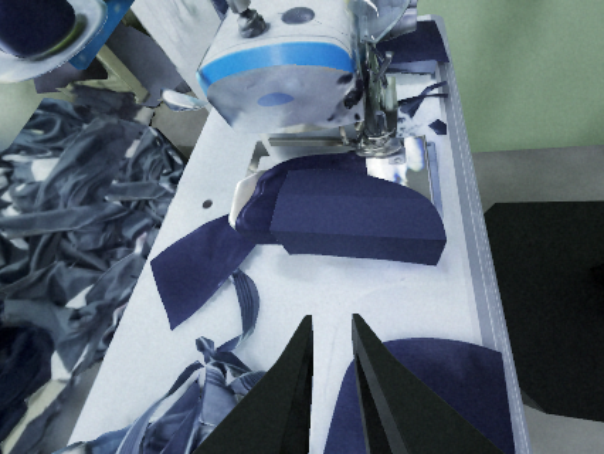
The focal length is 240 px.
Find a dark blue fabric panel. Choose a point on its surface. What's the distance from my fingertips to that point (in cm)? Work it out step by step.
Where the fingertips would meet: at (332, 325), depth: about 10.4 cm
Dark blue fabric panel: at (321, 216), depth: about 23.3 cm
Ahead = object depth - fingertip depth = 23.3 - 10.4 = 12.9 cm
Right of the fingertips: about -0.7 cm
Down from the fingertips: about -5.3 cm
Straight-line distance = sqrt(ahead^2 + right^2 + down^2) = sqrt(12.9^2 + (-0.7)^2 + (-5.3)^2) = 14.0 cm
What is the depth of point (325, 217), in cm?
23.1
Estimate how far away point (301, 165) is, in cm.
27.2
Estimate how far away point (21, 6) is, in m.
0.19
